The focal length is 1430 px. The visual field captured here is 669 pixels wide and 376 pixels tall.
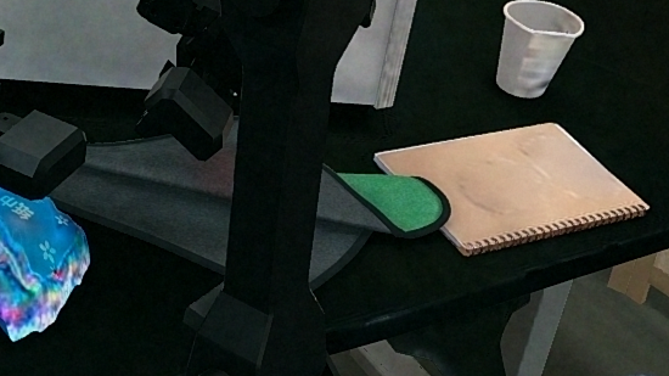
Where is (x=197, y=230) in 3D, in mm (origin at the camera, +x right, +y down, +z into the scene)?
(-110, 34, 1147)

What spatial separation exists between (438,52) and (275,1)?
80.3 centimetres

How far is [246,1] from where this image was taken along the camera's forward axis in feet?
2.286

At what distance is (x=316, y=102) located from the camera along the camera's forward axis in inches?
29.74

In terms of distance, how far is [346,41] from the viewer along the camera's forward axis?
29.50 inches

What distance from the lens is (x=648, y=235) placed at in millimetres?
1267

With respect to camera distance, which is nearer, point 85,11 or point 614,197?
point 85,11

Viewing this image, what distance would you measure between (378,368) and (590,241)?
0.957 metres

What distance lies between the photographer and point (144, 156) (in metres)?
1.199

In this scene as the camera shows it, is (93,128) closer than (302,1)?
No

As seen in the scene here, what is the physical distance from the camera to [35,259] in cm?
104.2

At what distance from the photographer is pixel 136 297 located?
1.074m

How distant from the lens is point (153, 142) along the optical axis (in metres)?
1.234

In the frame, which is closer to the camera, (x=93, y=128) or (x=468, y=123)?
(x=93, y=128)

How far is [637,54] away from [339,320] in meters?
0.616

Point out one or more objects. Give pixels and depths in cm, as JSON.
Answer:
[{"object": "brown spiral notebook", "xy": [544, 183], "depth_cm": 128.9}, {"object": "blue plastic packet", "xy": [27, 282], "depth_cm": 102.4}]

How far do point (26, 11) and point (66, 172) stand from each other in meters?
0.307

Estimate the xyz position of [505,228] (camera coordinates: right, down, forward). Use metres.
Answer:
(0.146, 0.034, 1.219)
